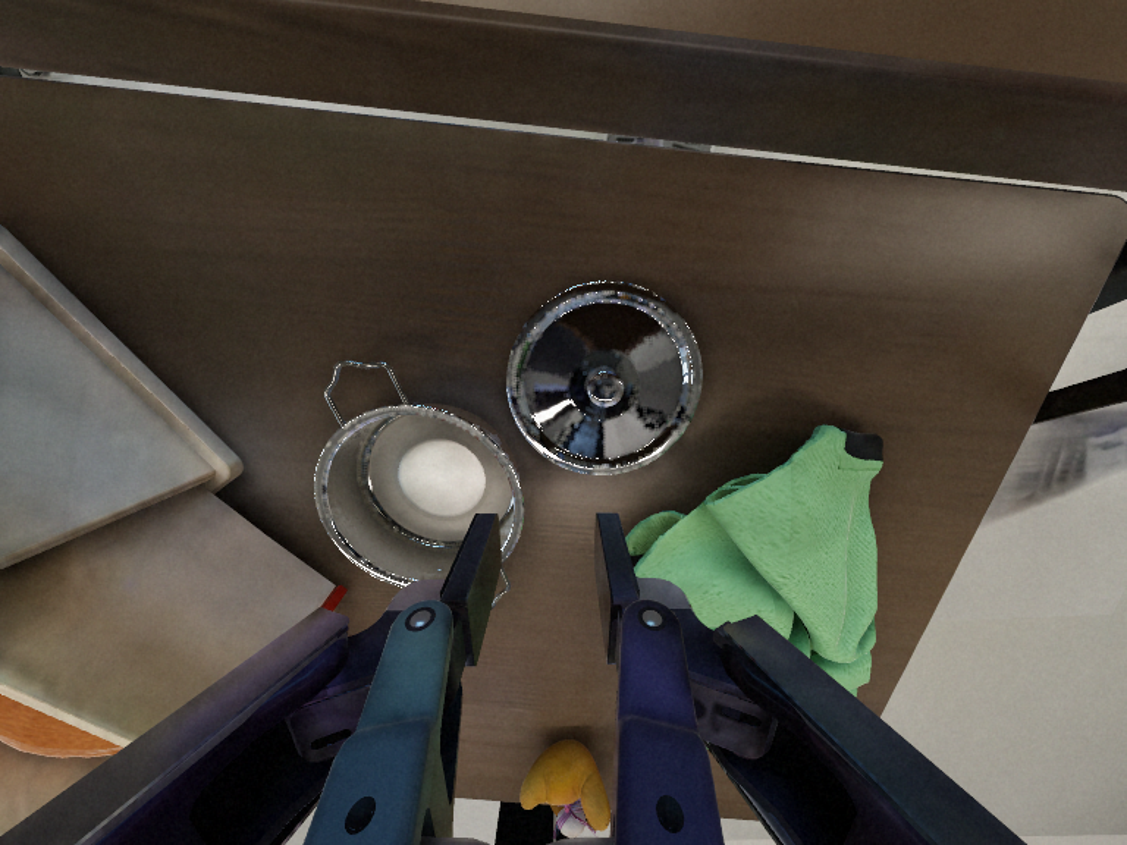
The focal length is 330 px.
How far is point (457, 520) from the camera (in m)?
0.19
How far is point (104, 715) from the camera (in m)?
0.11
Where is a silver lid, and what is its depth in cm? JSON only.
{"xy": [581, 402], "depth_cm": 16.7}
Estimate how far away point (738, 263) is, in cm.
15.3
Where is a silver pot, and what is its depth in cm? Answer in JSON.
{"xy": [414, 458], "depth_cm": 18.1}
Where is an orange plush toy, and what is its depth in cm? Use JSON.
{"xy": [555, 772], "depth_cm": 22.1}
